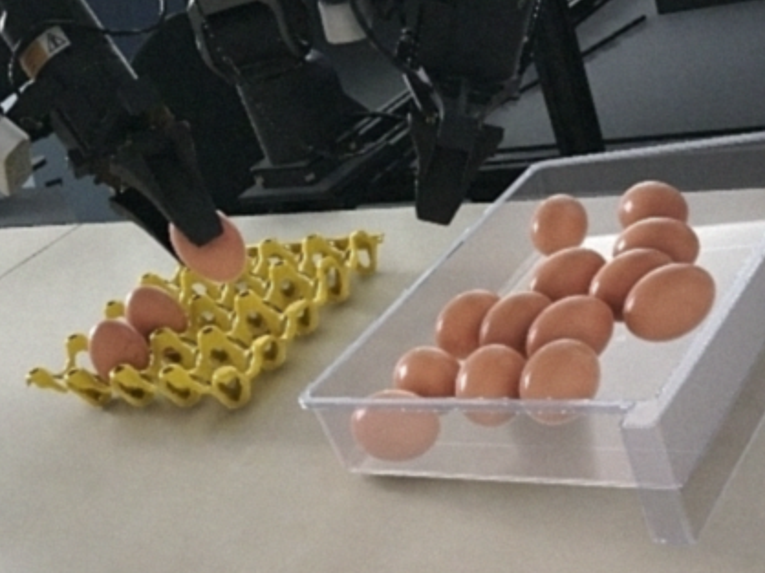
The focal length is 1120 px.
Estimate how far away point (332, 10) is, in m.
0.59
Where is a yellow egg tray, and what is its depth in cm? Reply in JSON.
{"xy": [171, 379], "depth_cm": 76.9}
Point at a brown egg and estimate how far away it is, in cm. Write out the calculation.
Pixel: (215, 266)
Edges: (181, 258), (243, 241)
Size in pixels = sqrt((243 - 181)**2 + (258 - 241)**2) = 64 px
Real size ~ 4.2 cm
Depth = focal length * real size / size in pixels = 1120 * 4.2 / 64 = 73.5 cm
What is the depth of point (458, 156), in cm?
65.0
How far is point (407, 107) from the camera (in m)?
1.27
